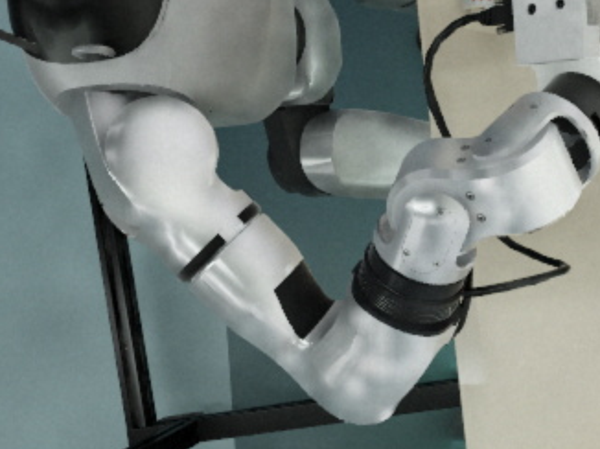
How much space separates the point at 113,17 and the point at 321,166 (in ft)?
1.355

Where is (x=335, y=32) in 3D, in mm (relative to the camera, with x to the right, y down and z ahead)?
(37, -202, 940)

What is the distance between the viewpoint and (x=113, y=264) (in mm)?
1683

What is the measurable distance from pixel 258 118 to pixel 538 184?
342mm

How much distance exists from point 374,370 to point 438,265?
0.086m

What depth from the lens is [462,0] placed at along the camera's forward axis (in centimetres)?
75.6

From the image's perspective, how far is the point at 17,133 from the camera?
192.0 centimetres

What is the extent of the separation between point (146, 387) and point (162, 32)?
1.223 metres

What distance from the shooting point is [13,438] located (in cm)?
193.0

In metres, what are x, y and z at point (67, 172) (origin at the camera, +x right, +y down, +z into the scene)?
(-0.463, -0.108, 1.876)

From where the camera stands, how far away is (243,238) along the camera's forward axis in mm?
565

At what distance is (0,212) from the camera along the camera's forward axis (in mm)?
1937

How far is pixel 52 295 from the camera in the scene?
6.206 feet

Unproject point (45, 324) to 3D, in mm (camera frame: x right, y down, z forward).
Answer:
(-504, 196, 1899)

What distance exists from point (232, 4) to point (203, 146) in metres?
0.104

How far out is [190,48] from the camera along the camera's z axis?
1.874 ft

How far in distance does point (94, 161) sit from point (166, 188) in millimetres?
53

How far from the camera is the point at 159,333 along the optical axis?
180.0 cm
